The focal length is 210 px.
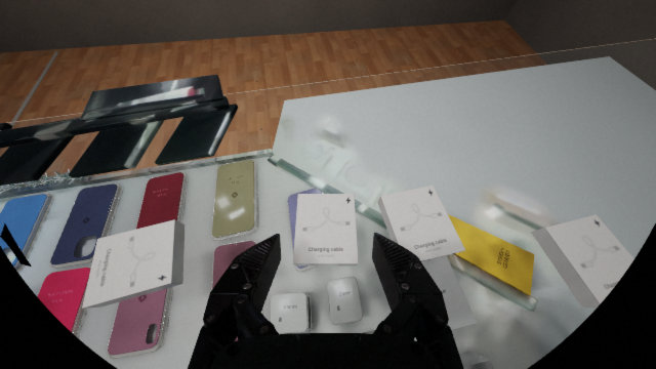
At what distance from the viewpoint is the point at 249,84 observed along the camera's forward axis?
181.6 cm

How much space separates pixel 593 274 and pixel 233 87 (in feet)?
6.998

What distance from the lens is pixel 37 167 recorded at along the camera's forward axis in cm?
26.5

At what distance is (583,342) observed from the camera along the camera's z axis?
0.035 ft

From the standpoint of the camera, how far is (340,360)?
0.242ft

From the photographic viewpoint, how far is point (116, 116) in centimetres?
27.8

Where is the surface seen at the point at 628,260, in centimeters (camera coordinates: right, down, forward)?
(31.2, 7.9, 21.7)

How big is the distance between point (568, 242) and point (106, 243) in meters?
0.498

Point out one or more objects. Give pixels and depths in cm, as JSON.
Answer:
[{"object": "white cable box", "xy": [321, 217], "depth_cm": 23.8}]

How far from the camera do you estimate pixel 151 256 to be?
0.218m

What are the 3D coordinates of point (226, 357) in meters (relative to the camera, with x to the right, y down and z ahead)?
(-0.037, 0.062, 0.075)

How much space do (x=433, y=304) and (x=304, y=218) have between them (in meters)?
0.151

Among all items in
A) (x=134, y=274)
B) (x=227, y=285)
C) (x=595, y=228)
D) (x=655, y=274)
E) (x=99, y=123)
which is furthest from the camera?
(x=99, y=123)

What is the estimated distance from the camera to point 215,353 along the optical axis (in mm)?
95

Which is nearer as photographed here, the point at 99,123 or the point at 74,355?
the point at 74,355

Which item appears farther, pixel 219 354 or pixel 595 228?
pixel 595 228

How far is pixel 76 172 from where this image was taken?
0.261m

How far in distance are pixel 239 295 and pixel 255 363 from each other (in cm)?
5.4
